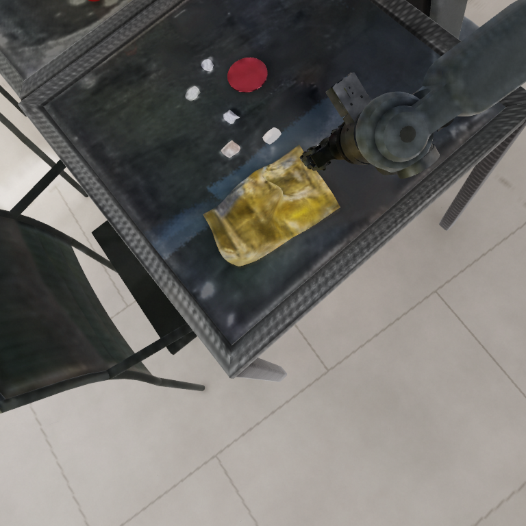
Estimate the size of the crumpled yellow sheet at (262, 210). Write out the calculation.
Real size ≈ 24.5 cm
Edges: (215, 240), (320, 176)
Size in the image = √((320 − 215)² + (240 − 176)²) = 123 px
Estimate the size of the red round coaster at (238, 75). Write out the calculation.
Real size ≈ 9.1 cm
Edges: (227, 74), (267, 74)
Size in the image = 267 − 227 = 40 px
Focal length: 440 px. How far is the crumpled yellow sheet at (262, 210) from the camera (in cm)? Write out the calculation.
Depth = focal length × real size / size in the image = 440 × 24.5 / 123 = 87.6 cm
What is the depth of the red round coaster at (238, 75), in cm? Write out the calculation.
Depth = focal length × real size / size in the image = 440 × 9.1 / 40 = 100.1 cm
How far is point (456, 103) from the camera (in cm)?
50.1
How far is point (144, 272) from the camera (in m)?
1.17
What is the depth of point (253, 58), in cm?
98.2
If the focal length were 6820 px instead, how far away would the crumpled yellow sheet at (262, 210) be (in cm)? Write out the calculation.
Depth = focal length × real size / size in the image = 6820 × 24.5 / 123 = 1358.5 cm
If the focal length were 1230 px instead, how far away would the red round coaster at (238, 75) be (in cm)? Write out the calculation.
Depth = focal length × real size / size in the image = 1230 × 9.1 / 40 = 279.8 cm
